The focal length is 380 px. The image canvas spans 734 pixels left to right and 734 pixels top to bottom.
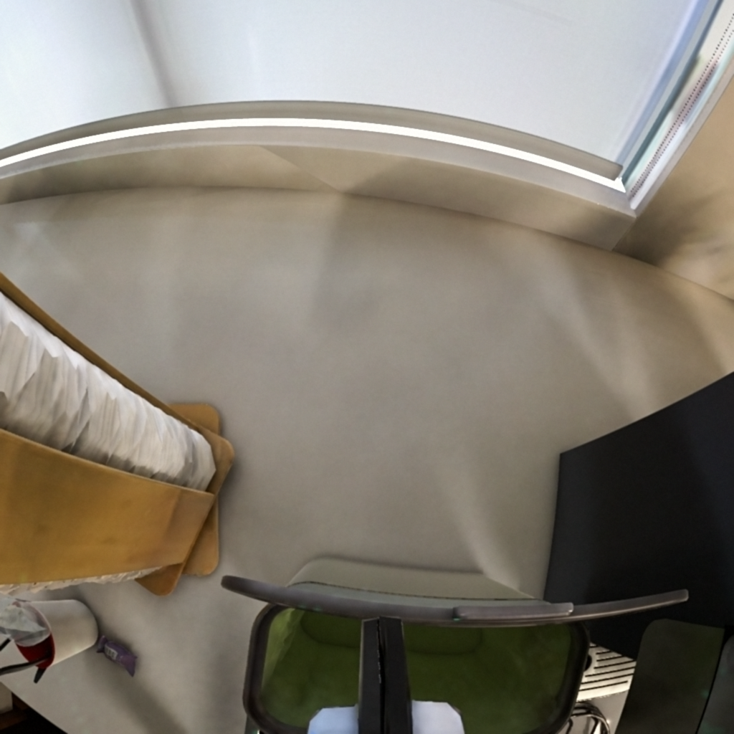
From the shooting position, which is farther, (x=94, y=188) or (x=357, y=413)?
(x=94, y=188)

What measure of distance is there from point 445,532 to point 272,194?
0.62 m

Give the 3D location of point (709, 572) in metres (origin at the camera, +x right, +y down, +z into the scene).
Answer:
(0.241, 0.145, 0.160)

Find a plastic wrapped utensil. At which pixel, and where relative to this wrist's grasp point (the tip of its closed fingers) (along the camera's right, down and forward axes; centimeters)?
(14,611), offset (-35.3, 16.3, 10.7)

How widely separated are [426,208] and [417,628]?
63.9 centimetres

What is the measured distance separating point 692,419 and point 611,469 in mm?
125

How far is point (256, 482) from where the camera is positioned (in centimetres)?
44.2

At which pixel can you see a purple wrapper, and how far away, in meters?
(128, 661), 0.325 meters

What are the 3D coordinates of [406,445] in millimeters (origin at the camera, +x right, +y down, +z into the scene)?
(50, 98, 465)

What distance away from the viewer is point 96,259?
57.7cm

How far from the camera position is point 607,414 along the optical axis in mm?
483

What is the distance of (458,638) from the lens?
14.32 inches

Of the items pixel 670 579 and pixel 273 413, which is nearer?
pixel 670 579

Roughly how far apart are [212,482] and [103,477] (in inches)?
8.52

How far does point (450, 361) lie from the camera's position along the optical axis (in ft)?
1.67

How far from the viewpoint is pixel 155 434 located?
0.28 meters

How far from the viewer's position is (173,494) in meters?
0.31

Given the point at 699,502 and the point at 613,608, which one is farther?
the point at 699,502

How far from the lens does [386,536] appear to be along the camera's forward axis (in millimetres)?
421
